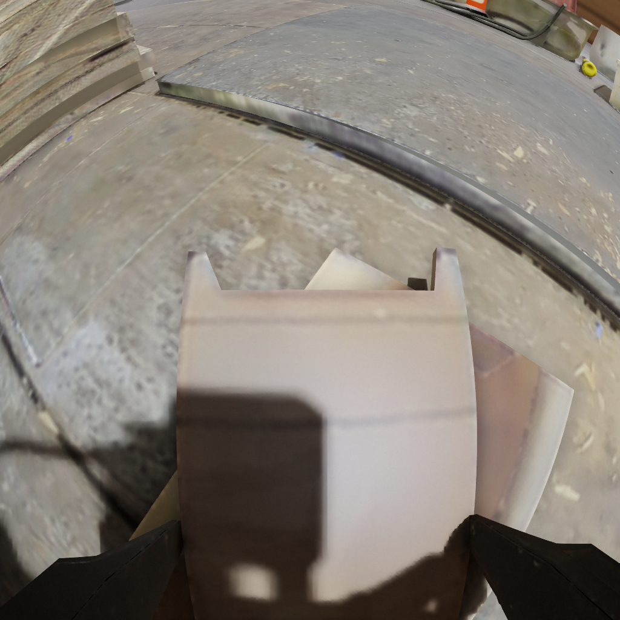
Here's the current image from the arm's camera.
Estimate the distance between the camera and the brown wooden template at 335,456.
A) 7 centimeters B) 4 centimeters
A

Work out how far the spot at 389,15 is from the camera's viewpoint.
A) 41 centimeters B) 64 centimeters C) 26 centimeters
C

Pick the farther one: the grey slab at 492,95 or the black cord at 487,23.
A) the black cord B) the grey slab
A

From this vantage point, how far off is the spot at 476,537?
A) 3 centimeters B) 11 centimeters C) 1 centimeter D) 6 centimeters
D

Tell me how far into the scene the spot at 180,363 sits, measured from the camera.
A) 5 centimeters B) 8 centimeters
B

